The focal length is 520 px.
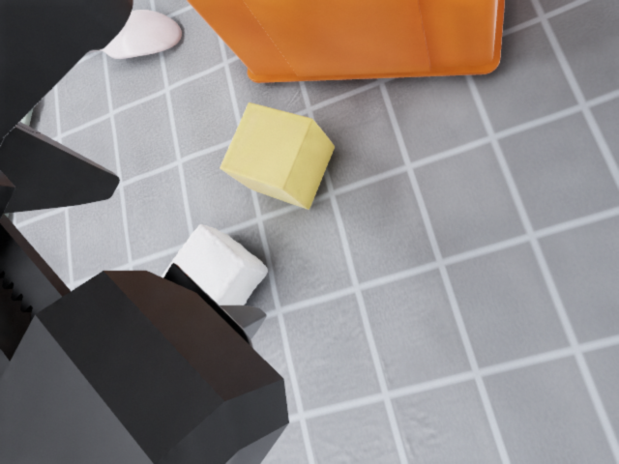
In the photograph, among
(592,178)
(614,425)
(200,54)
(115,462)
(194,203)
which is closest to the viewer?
(115,462)

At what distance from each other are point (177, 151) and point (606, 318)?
22.1cm

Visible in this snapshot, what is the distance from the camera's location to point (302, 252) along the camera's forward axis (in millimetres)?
250

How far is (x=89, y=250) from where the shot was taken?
0.959 ft

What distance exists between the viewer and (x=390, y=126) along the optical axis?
0.250 m

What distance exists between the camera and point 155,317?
3.51 inches

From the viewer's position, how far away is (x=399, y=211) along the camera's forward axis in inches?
9.41

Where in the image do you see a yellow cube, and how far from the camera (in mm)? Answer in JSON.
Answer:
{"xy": [292, 162], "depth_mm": 224}

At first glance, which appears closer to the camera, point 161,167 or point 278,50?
point 278,50

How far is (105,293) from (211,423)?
1.17 inches

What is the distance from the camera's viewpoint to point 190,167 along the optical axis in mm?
282

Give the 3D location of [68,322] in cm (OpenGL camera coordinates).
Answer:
(-4.0, -1.5, -8.6)

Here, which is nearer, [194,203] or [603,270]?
[603,270]

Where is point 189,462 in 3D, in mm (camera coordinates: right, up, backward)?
(-18, -34, -76)

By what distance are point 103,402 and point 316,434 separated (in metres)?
0.164

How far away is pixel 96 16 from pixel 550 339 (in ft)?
0.634

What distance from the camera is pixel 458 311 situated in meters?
0.220

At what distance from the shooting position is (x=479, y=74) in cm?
24.2
